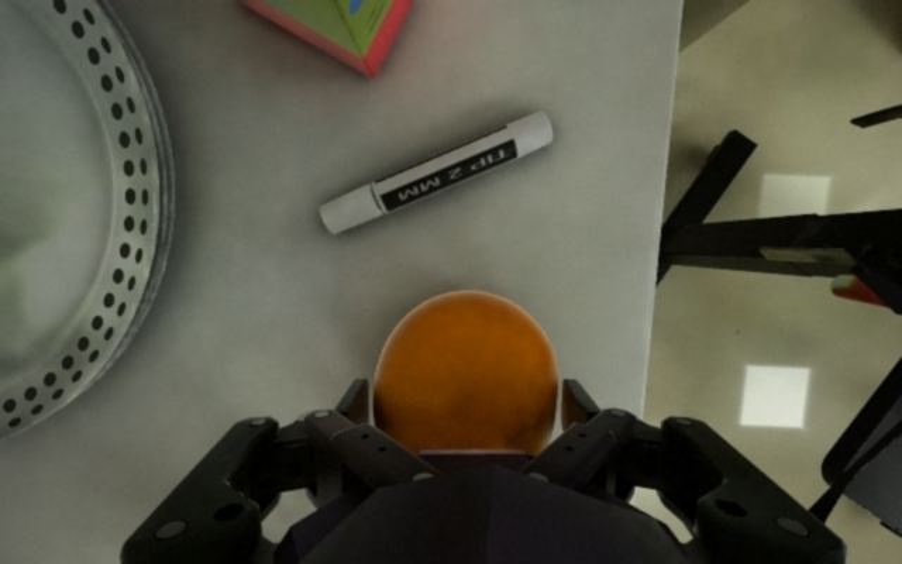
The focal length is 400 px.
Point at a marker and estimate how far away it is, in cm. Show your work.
Pixel: (491, 148)
Edges: (375, 199), (550, 125)
Size in pixels = sqrt((550 - 375)^2 + (199 - 125)^2) = 190 px
Actual size: about 9.2 cm
Distance from the camera = focal length * actual size / size in pixels = 400 * 9.2 / 190 = 19.4 cm
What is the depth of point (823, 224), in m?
0.572
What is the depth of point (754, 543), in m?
0.080
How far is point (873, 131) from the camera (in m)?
1.043
